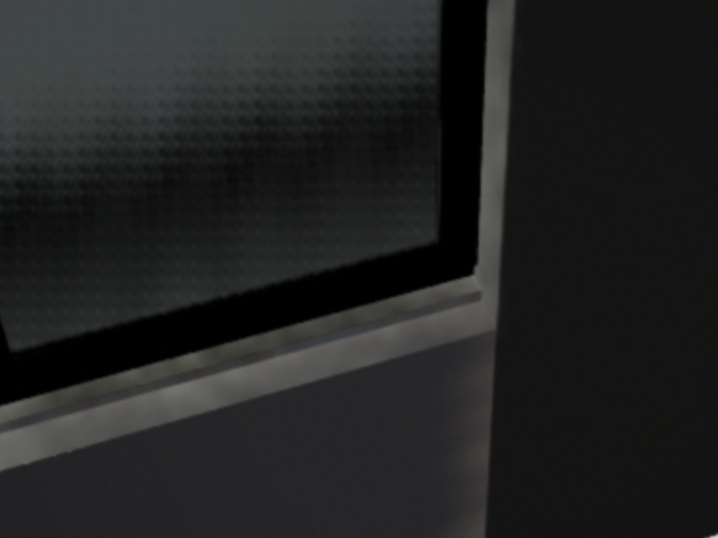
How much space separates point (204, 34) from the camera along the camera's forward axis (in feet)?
5.66

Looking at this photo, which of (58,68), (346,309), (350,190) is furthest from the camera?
(346,309)

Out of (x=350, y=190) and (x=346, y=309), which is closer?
(x=350, y=190)

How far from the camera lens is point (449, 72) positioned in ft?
6.12

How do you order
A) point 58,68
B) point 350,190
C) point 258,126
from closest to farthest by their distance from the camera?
1. point 58,68
2. point 258,126
3. point 350,190

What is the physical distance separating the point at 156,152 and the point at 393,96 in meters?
0.28

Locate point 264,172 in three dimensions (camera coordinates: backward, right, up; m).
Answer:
(-1.892, -0.108, 0.111)

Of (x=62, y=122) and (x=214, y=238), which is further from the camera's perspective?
(x=214, y=238)

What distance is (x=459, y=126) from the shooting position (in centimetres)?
193.3

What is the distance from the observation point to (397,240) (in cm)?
205.0

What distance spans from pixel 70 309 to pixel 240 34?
0.42 metres

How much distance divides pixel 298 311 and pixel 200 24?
1.576 feet

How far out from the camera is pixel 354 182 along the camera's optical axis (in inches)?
76.82

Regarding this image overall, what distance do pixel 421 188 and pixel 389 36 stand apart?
25.0cm

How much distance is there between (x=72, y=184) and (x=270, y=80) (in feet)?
0.80

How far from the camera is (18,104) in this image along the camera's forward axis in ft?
5.62

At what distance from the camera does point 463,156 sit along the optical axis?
1.97m

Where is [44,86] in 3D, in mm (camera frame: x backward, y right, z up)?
(-1706, -320, 186)

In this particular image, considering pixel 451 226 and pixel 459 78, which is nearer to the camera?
pixel 459 78

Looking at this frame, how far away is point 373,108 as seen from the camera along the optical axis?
1877 mm

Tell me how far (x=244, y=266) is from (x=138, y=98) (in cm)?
30.9

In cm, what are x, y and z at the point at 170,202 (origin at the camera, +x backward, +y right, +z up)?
(-187.7, -21.3, 7.6)

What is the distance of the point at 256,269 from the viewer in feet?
6.57
